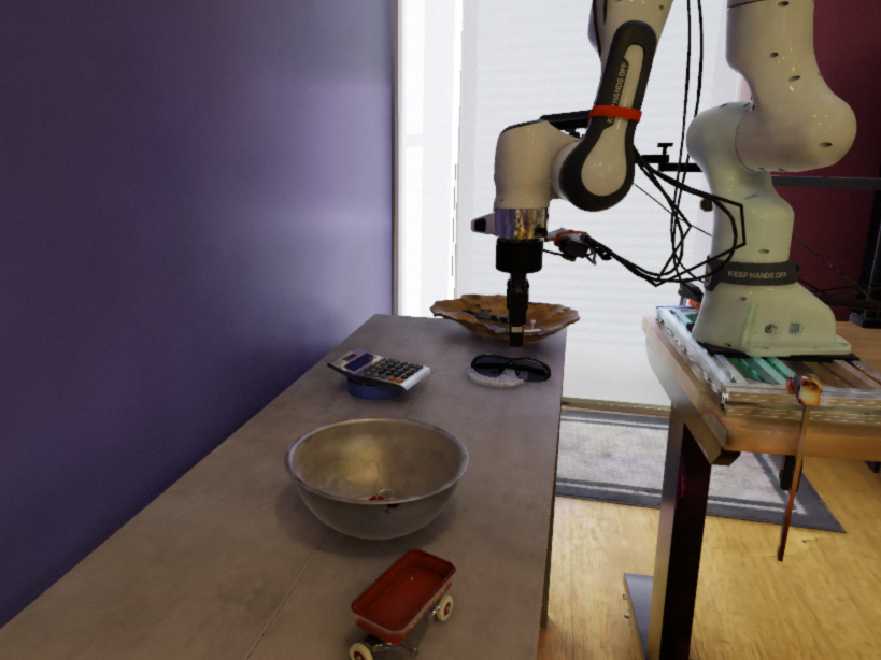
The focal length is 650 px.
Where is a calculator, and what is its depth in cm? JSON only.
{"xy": [360, 368], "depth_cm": 107.6}
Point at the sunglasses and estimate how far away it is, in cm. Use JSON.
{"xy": [536, 371], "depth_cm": 110.3}
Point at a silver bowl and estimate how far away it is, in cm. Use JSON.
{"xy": [332, 461], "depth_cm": 77.7}
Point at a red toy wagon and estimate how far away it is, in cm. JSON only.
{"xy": [394, 608], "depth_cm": 54.3}
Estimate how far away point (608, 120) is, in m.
0.89
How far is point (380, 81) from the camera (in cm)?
163.2
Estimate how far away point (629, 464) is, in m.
2.35
